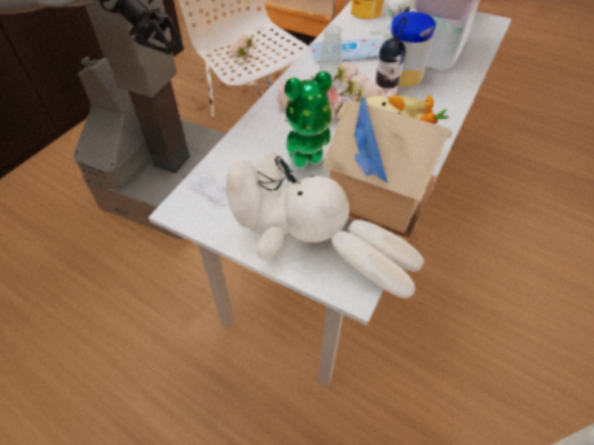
Compute the norm of the vector from the white rabbit plush toy at pixel (326, 203) to the point at (461, 29). Use m.
About 0.8 m.

Out of the point at (461, 39) and the green bear figurine at pixel (307, 93), which one is the farther away?
The point at (461, 39).

How far is the white perforated chair at pixel (223, 26) beyond the wooden toy house at pixel (404, 161) as seen from the camera? Use m.
About 1.2 m.

Depth of the point at (163, 162) minus depth of the blue folded sheet at pixel (368, 164)? Use m.
About 0.8 m.

If I'm looking through this camera, how far away is the white rabbit plush toy at pixel (326, 203)? Use m.
About 1.0 m.

